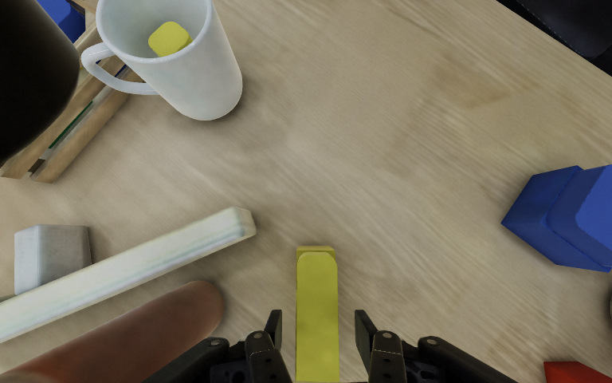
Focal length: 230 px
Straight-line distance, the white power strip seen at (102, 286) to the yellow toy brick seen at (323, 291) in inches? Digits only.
6.3
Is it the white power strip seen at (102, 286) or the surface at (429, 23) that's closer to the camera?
white power strip seen at (102, 286)
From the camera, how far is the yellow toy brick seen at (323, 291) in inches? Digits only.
6.1
